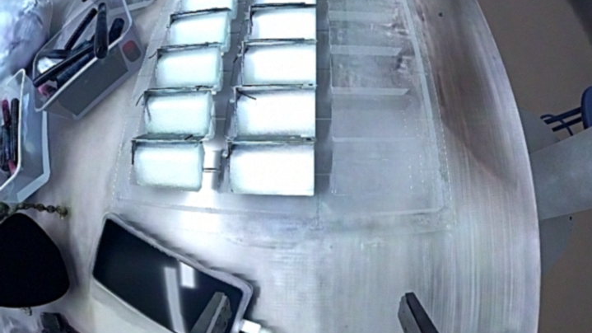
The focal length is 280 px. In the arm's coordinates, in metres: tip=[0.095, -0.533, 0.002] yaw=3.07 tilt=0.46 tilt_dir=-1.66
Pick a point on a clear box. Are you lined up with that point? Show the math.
Clear box: at (60, 90)
Spot straight below the gripper: (314, 277)
Offset right in the image ~ -0.266 m
Offset up in the image ~ 0.149 m
Image right, in the arm's axes = (cos(yaw), sin(yaw)) = (cos(3.07), sin(3.07)) = (-0.997, 0.072)
Image up, in the arm's axes = (-sin(yaw), cos(yaw)) = (-0.072, -0.997)
Move = offset right * image right + offset up * image up = -0.266 * (-0.997, 0.072) + 0.149 * (-0.072, -0.997) = (0.254, -0.168) m
Target = tip + move = (0.095, -0.533) + (0.254, -0.168) = (0.349, -0.701) m
Distance to move = sqrt(0.254**2 + (-0.168)**2) = 0.305 m
Lined up (within 0.02 m)? 0.305 >= 0.02, so no
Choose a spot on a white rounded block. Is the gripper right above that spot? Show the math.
White rounded block: at (292, 165)
Spot straight below the gripper: (314, 277)
Offset right in the image ~ -0.018 m
Offset up in the image ~ 0.092 m
Image right, in the arm's axes = (cos(yaw), sin(yaw)) = (cos(3.07), sin(3.07)) = (-0.997, 0.072)
Image up, in the arm's axes = (-sin(yaw), cos(yaw)) = (-0.072, -0.997)
Move = offset right * image right + offset up * image up = -0.018 * (-0.997, 0.072) + 0.092 * (-0.072, -0.997) = (0.011, -0.093) m
Target = tip + move = (0.095, -0.533) + (0.011, -0.093) = (0.106, -0.626) m
Distance to move = sqrt(0.011**2 + (-0.093)**2) = 0.094 m
Lined up (within 0.02 m)? 0.094 >= 0.02, so no
